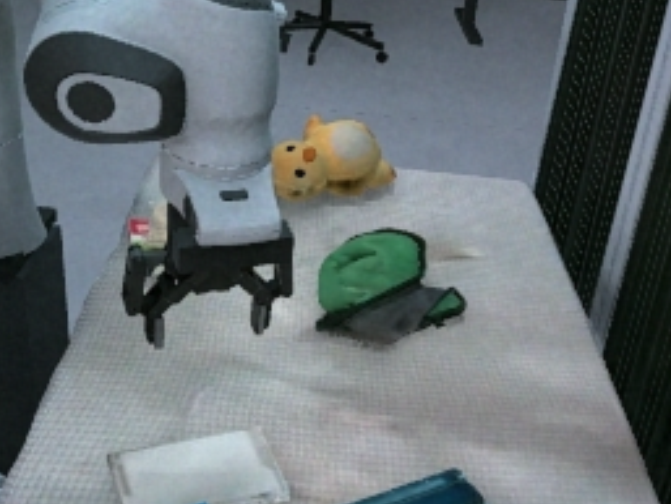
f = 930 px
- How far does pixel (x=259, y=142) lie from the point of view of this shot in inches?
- 29.2 inches
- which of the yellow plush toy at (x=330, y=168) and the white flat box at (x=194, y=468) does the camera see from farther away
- the yellow plush toy
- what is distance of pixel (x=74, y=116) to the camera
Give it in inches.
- 27.1 inches
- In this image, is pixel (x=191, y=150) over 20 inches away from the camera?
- yes
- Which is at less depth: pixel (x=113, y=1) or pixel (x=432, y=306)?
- pixel (x=113, y=1)
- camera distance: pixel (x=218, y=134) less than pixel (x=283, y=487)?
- yes
